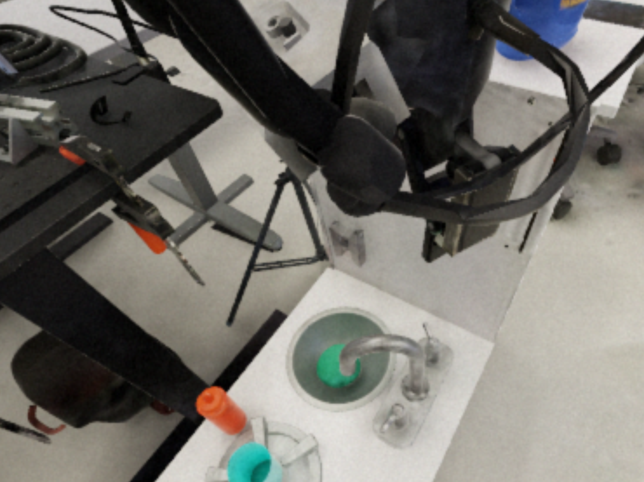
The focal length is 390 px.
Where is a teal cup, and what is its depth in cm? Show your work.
Pixel: (246, 472)
Opposite edges: (228, 468), (281, 468)
Span in pixels = 281 - 228 = 53 px
Actual span ≈ 5.9 cm
Distance from the camera = focal length · actual span / span in pixels = 390 · 5.9 / 53 = 43.4 cm
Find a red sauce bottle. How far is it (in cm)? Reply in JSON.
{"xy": [214, 408], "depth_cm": 45.1}
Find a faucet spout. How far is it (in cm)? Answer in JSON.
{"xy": [355, 350], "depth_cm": 41.9}
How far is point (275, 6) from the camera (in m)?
0.115
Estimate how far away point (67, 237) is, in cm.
132.5
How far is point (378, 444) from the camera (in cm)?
50.7
